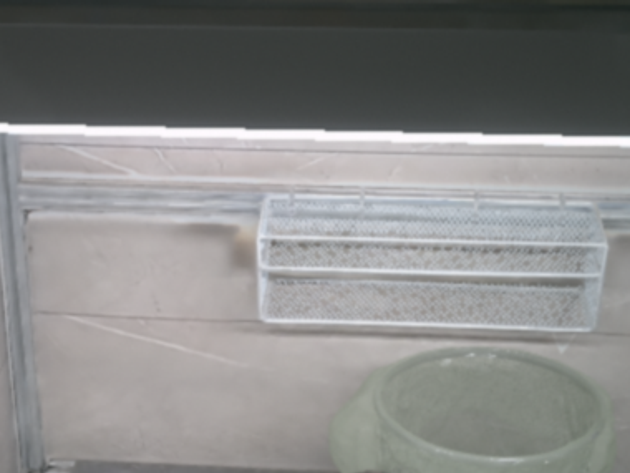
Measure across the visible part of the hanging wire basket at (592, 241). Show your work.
Real size ≈ 45.3 cm
Opposite edges: (257, 264), (606, 266)
Size in pixels = √((606 − 257)² + (266 − 264)²) = 349 px
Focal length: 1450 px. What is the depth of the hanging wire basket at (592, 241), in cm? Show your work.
Depth = focal length × real size ÷ size in pixels = 1450 × 45.3 ÷ 349 = 188.2 cm
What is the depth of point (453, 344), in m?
2.027
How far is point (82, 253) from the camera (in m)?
2.025
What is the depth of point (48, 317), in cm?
208.4
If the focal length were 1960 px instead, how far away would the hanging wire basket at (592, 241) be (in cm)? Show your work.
Depth = focal length × real size ÷ size in pixels = 1960 × 45.3 ÷ 349 = 254.4 cm
